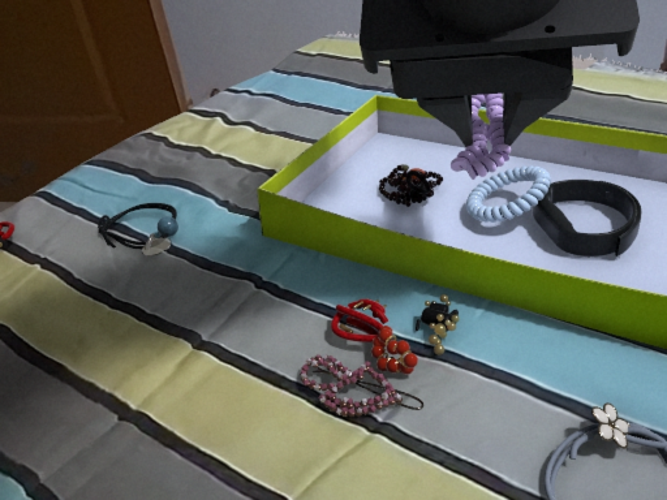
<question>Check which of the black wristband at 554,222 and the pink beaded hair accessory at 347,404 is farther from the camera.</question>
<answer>The black wristband</answer>
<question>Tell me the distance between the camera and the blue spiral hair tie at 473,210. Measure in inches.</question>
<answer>Approximately 15.8 inches</answer>
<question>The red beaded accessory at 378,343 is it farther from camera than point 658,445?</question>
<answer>Yes</answer>
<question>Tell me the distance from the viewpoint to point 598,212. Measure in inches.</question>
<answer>Approximately 16.0 inches</answer>
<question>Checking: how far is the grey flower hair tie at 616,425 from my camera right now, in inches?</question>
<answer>Approximately 10.7 inches</answer>
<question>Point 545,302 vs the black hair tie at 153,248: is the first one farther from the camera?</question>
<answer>No</answer>
